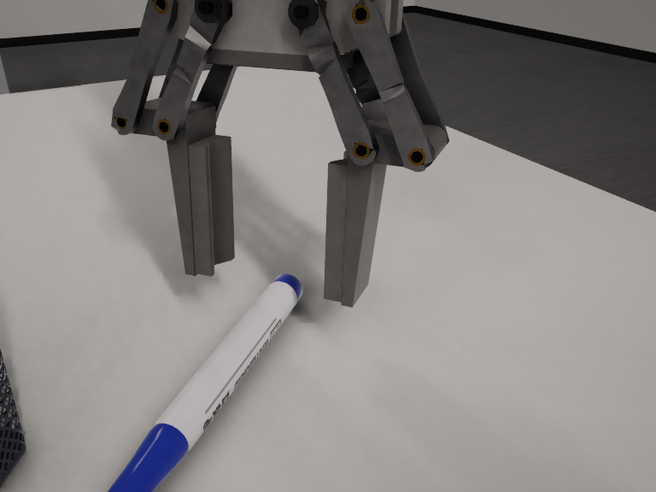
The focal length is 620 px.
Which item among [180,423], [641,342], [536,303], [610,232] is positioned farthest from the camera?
[610,232]

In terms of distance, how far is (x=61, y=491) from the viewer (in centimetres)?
19.6

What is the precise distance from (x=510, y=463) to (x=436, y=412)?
0.032 m

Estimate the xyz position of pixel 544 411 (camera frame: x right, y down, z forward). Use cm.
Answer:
(8.0, 6.1, 22.8)

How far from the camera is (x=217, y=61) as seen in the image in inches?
8.74

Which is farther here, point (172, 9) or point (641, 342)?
point (641, 342)

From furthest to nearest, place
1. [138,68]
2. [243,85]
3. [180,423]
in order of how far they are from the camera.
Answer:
[243,85] → [138,68] → [180,423]

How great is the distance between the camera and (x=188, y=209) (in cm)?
25.0

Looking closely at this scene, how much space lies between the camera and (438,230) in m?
0.357

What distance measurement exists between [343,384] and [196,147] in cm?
10.9

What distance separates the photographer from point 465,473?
0.203 metres

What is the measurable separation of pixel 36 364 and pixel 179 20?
0.485 feet

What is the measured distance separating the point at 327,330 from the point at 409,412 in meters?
0.058

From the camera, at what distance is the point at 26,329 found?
10.70 inches

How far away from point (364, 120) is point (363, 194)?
28 millimetres

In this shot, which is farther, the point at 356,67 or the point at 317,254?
the point at 317,254

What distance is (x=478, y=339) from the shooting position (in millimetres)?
266

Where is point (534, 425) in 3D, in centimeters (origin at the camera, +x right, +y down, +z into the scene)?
(7.4, 6.5, 22.2)

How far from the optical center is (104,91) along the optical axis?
62.8 centimetres

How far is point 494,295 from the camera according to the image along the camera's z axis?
0.297 meters

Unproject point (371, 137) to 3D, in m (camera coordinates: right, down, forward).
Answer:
(0.015, -0.036, 0.208)

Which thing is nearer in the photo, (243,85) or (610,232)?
(610,232)

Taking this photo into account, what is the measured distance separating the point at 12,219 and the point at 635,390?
1.119 ft
